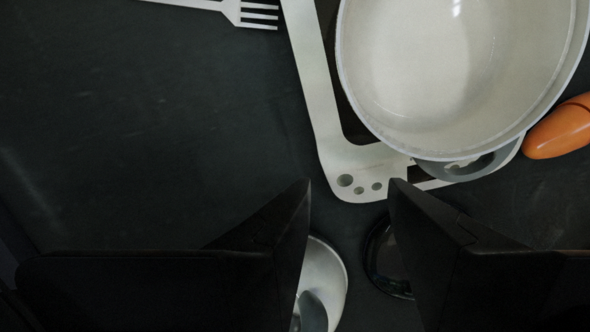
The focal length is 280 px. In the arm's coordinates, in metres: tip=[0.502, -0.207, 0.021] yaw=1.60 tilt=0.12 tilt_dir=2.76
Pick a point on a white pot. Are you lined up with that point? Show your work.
White pot: pixel (426, 14)
Where the gripper would land: (334, 135)
Gap right in the picture: about 0.056 m
Gap up in the picture: about 0.076 m
Picture right, in the arm's axes = (cos(yaw), sin(yaw)) = (cos(1.60), sin(1.60)) = (-0.029, 1.000)
Picture up, in the arm's axes = (-sin(yaw), cos(yaw)) = (-1.000, -0.029)
Move = gap right * picture right + gap up * picture up = 0.056 * (-0.029, 1.000) + 0.076 * (-1.000, -0.029) = (-0.078, 0.054) m
New position = tip + move = (0.502, -0.207) + (-0.078, 0.054) = (0.424, -0.153) m
Distance to move = sqrt((-0.078)^2 + 0.054^2) = 0.095 m
Lined up (within 0.02 m)? 0.095 >= 0.02, so no
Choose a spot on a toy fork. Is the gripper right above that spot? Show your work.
Toy fork: pixel (233, 11)
Where the gripper would land: (334, 135)
Gap right in the picture: about -0.070 m
Gap up in the picture: about 0.083 m
Picture right, in the arm's axes = (cos(yaw), sin(yaw)) = (cos(1.60), sin(1.60)) = (-0.029, 1.000)
Picture up, in the arm's axes = (-sin(yaw), cos(yaw)) = (-1.000, -0.029)
Move = gap right * picture right + gap up * picture up = -0.070 * (-0.029, 1.000) + 0.083 * (-1.000, -0.029) = (-0.081, -0.072) m
New position = tip + move = (0.502, -0.207) + (-0.081, -0.072) = (0.421, -0.279) m
Distance to move = sqrt((-0.081)^2 + (-0.072)^2) = 0.108 m
Lined up (within 0.02 m)? 0.108 >= 0.02, so no
